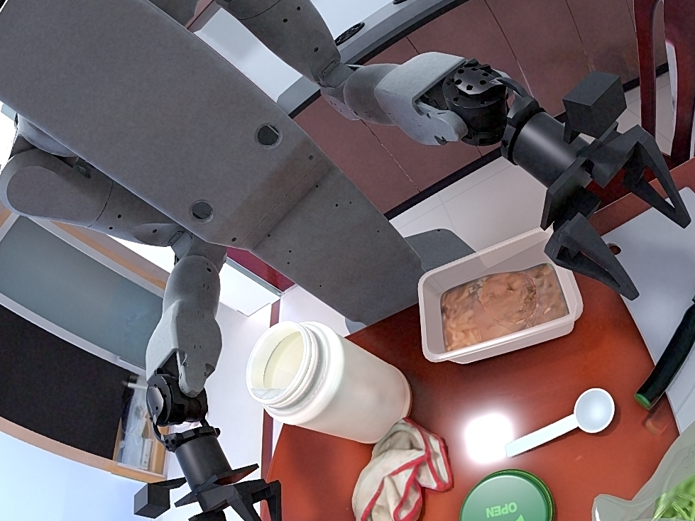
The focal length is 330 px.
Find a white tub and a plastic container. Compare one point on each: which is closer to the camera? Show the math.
White tub: at (305, 392), depth ≈ 32.2 cm
Plastic container: at (521, 254), depth ≈ 36.8 cm
Compare the depths: 32.2 < 36.8
Answer: white tub
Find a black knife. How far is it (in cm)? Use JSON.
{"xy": [670, 357], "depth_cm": 21.0}
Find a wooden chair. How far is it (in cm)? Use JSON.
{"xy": [649, 105], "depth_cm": 45.2}
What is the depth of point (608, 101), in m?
0.120
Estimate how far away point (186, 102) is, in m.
0.285
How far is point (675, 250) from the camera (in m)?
0.246
